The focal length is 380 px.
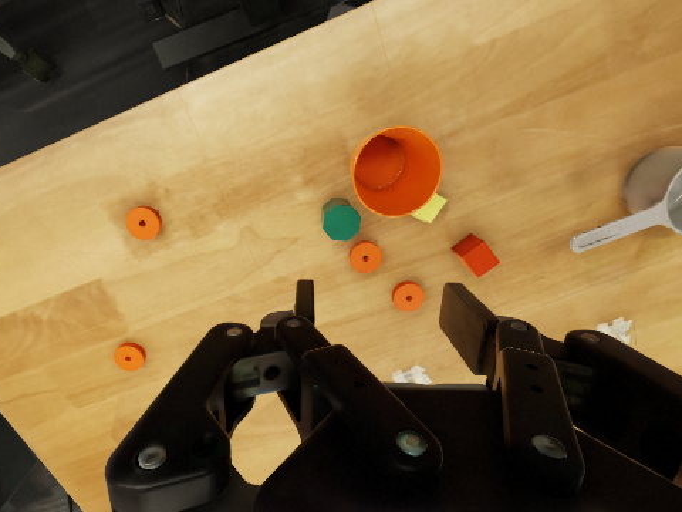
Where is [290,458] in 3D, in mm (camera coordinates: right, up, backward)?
(-10, -41, -75)

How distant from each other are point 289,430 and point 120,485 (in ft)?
1.632

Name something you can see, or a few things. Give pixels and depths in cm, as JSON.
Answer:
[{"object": "orange cup", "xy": [405, 172], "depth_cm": 40.0}, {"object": "orange disk", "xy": [399, 292], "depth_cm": 45.2}, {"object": "green octagonal block", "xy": [344, 228], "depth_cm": 38.8}]

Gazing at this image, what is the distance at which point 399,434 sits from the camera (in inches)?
2.93

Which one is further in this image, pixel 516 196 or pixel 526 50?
pixel 516 196

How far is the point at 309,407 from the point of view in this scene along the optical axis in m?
0.101

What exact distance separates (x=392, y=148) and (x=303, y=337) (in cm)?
32.6

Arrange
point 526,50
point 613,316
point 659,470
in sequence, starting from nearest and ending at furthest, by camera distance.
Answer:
point 659,470 < point 526,50 < point 613,316

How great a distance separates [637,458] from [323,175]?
341 millimetres

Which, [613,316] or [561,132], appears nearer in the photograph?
[561,132]

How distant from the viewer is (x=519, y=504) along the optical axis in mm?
71

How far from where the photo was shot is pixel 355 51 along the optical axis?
368 millimetres

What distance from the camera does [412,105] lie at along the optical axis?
0.392 m

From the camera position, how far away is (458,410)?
0.302ft

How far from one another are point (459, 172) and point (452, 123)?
0.052 m

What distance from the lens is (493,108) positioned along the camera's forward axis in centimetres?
40.4

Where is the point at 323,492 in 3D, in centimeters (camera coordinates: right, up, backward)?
(-0.3, -4.2, -6.8)

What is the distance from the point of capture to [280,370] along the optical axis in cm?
11.7
